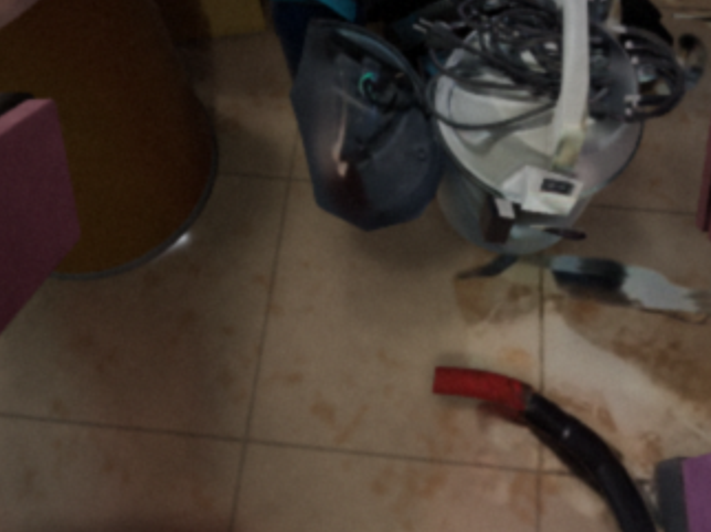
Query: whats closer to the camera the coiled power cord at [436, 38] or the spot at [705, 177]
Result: the spot at [705, 177]
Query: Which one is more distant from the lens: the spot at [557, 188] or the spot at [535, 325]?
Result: the spot at [535, 325]
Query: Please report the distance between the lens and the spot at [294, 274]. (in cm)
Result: 114.2 centimeters
